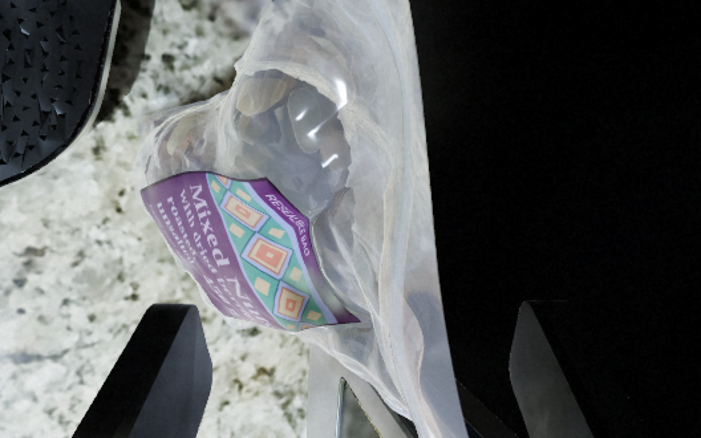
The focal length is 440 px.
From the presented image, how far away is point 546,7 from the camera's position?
0.11 metres

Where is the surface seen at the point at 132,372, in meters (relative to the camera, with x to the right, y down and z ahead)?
(-0.031, 0.021, 0.065)

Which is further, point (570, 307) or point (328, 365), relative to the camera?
point (328, 365)

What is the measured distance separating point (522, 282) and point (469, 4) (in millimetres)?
93

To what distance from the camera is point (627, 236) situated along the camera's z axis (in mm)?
93

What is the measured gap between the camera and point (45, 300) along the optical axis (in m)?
0.23

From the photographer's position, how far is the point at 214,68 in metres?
0.23

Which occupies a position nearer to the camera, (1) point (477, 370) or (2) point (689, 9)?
(2) point (689, 9)

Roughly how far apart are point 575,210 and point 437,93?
7.4 centimetres

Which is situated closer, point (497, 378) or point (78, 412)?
point (497, 378)

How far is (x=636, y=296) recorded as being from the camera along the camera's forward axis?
0.298ft

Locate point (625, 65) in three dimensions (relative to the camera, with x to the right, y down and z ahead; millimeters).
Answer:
(61, -34, 92)

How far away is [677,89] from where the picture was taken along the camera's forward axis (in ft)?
0.27

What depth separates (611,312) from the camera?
0.10 metres

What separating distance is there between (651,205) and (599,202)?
0.038ft

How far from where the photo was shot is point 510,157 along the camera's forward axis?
0.12 m

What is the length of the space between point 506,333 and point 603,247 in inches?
1.56
